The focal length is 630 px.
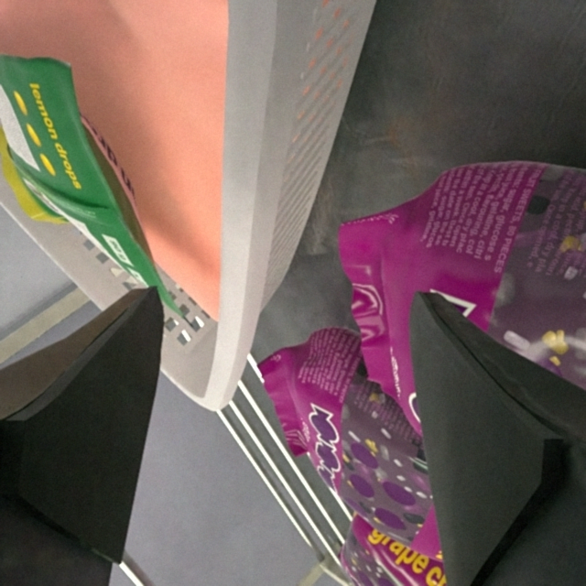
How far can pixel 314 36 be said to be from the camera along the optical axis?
0.184 meters

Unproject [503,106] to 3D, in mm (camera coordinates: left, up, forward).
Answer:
(-72, 64, 219)

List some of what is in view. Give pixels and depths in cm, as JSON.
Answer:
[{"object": "white plastic basket", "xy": [258, 167], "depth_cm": 15.2}, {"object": "green candy bag", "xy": [49, 127], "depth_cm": 24.2}]

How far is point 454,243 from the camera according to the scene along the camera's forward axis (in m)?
0.178

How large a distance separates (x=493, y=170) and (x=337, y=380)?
157 mm

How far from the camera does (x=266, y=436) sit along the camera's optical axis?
0.715 m

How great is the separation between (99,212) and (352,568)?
1.150 feet

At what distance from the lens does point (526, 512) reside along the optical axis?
84 millimetres

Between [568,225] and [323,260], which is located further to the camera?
[323,260]

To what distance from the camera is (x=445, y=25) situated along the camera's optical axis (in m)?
0.215

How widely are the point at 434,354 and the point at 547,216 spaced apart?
0.064 metres

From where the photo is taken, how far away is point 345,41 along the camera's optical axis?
224 mm

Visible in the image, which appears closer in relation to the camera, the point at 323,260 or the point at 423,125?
the point at 423,125

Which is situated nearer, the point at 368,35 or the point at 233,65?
the point at 233,65

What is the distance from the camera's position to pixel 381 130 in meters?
0.270

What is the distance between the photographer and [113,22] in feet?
0.776

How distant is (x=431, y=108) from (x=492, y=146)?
28 mm

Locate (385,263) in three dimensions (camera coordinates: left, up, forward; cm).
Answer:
(-3.0, 1.0, 20.7)
